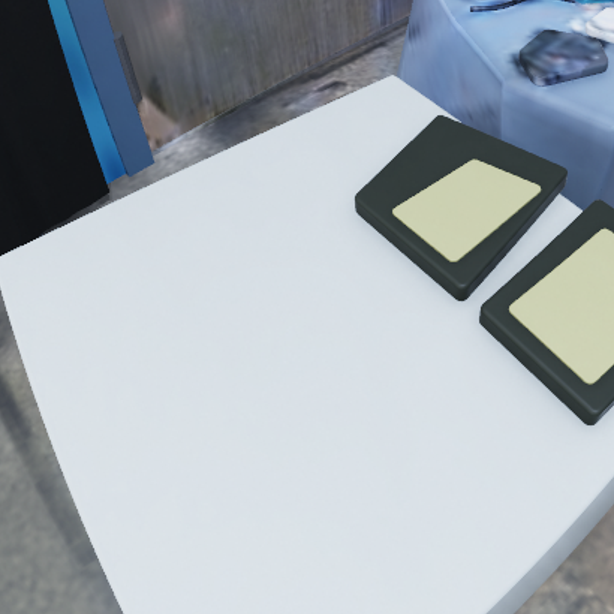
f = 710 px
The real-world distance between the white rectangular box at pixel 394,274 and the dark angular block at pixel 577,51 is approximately 0.355 m.
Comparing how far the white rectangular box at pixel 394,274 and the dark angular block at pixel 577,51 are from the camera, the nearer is the white rectangular box.
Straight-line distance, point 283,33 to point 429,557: 0.979 m.
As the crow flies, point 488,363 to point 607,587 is 0.362 m.
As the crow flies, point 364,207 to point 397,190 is 0.032 m.
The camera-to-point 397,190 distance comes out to 0.576 m.
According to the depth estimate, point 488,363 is 0.492 m from the camera.
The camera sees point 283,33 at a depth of 1.159 m.
